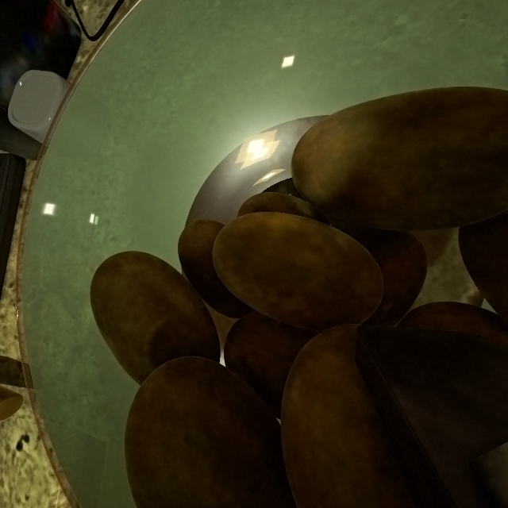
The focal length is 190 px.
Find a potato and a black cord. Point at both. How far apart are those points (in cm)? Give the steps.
Potato: at (300, 255), depth: about 7.0 cm
Black cord: at (97, 37), depth: about 24.1 cm
Difference across the image: about 35.3 cm
Depth difference = 24.1 - 7.0 = 17.1 cm
Distance = sqrt(difference across the image^2 + depth difference^2) = sqrt(35.3^2 + 17.1^2) = 39.2 cm
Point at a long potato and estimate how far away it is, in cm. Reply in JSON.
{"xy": [396, 162], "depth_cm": 6.9}
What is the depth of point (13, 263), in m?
0.25
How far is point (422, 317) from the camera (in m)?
0.09
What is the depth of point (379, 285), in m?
0.07
